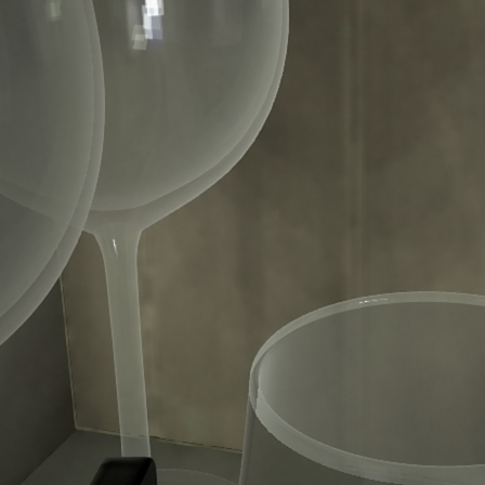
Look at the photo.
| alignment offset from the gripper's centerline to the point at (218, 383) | 6.7 cm left and 6.7 cm down |
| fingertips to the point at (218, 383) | 19.5 cm |
